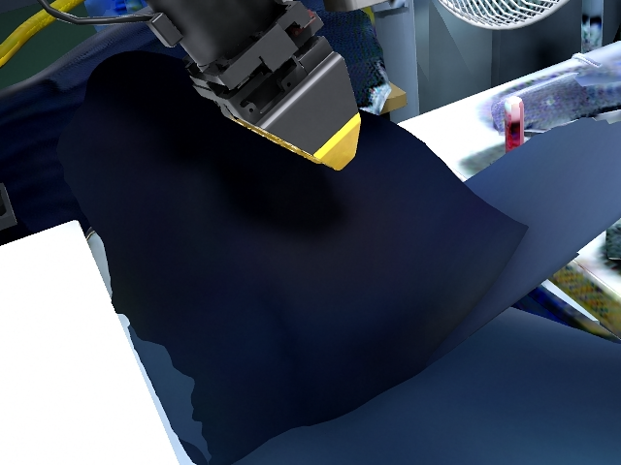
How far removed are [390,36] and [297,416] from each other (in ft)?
4.001

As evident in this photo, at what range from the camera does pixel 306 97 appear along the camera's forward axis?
46.9 cm

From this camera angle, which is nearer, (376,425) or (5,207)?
(376,425)

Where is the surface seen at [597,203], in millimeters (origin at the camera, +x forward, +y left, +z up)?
(636, -211, 21)

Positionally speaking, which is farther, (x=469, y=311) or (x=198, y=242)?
(x=469, y=311)

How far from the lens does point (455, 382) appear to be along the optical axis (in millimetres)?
606

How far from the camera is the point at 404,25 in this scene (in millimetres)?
1637

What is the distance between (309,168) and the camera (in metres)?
0.577

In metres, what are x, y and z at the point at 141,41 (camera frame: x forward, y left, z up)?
(1.303, 0.255, 0.289)

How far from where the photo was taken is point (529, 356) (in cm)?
61.5

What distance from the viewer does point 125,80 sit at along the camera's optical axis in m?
0.592

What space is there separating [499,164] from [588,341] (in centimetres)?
16.3

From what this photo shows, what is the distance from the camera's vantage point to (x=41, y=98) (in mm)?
1237

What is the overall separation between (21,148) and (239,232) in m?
0.741

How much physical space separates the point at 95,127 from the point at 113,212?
0.062 meters

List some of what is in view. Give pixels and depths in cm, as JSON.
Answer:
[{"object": "white pedestal fan", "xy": [505, 10], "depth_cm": 126.0}]

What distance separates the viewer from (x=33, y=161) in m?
1.201

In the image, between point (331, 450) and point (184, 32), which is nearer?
point (184, 32)
